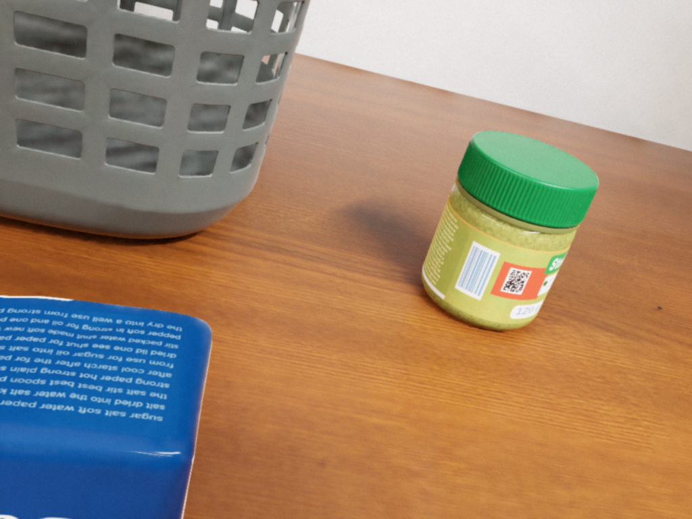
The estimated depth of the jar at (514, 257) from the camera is 33.4 cm.
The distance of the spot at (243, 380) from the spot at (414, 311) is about 11.0 cm.
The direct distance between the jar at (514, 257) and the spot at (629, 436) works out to 9.5 cm.
